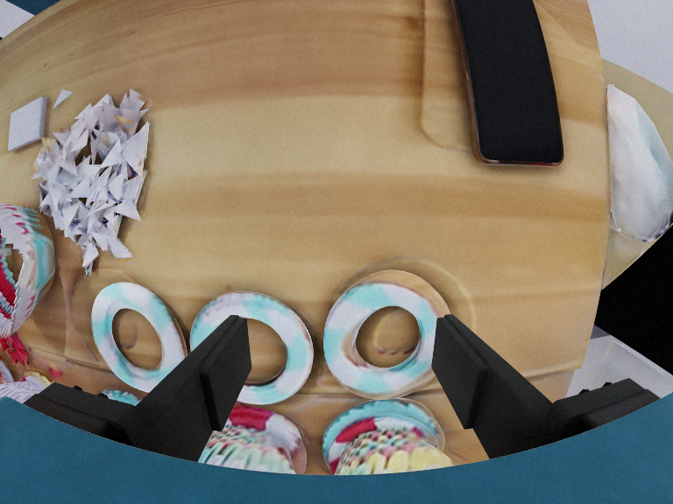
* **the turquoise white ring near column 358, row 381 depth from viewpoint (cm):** 21.3
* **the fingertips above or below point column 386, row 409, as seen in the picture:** above
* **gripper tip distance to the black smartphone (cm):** 22.7
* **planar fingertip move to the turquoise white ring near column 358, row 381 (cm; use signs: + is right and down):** [1.4, 7.1]
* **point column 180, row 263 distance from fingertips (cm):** 15.5
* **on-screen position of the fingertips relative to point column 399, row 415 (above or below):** above
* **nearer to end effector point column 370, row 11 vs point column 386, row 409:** point column 386, row 409
